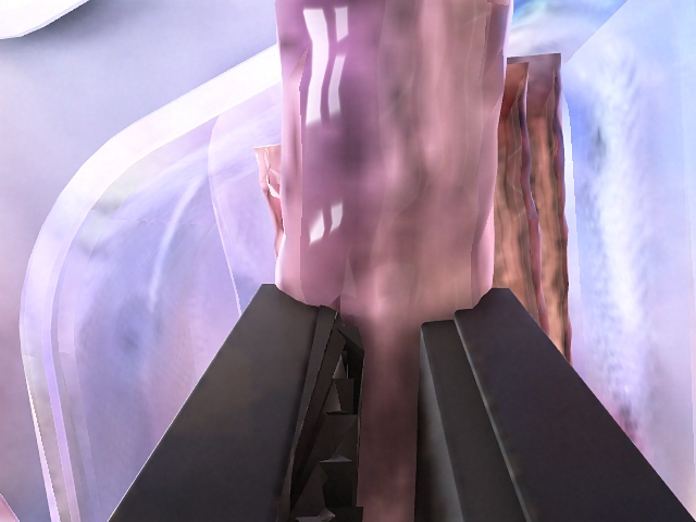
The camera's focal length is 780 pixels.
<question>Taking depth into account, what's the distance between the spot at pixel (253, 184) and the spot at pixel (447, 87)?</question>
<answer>11.9 centimetres</answer>
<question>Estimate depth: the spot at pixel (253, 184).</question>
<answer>18.0 centimetres</answer>
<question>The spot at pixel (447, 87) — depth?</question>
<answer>6.5 centimetres</answer>
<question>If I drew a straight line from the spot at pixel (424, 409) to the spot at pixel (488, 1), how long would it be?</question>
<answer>3.4 centimetres</answer>
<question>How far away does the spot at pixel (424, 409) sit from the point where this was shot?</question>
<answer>6.3 centimetres</answer>
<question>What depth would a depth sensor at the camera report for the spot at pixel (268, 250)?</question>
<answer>17.9 centimetres</answer>
